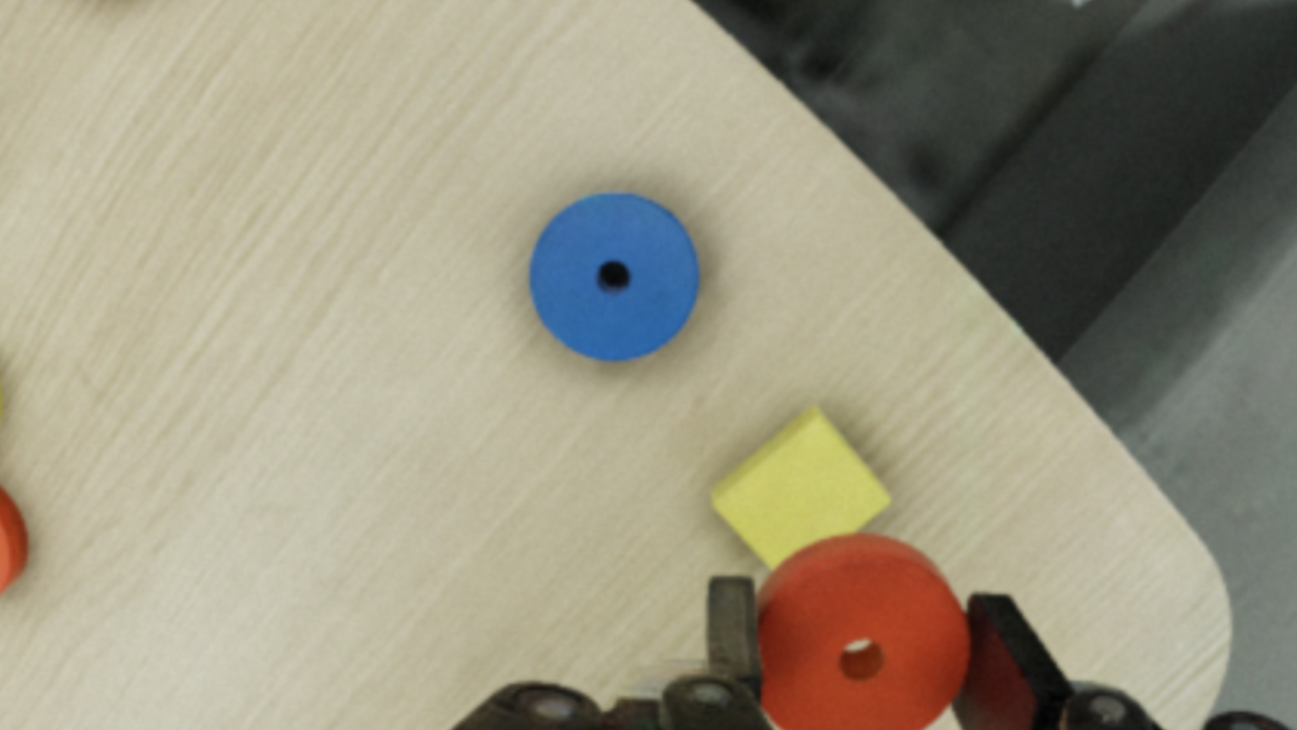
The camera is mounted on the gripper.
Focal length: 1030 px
<question>gripper aperture needed for the blue disc at [593, 229]?
1: 0.037 metres 2: 0.056 metres 3: 0.024 metres 4: 0.086 metres</question>
<answer>1</answer>
<question>For the log: distance between the red-orange ring at [898, 602] and the blue disc at [593, 229]?
1: 0.056 metres 2: 0.029 metres 3: 0.107 metres</question>
<answer>3</answer>
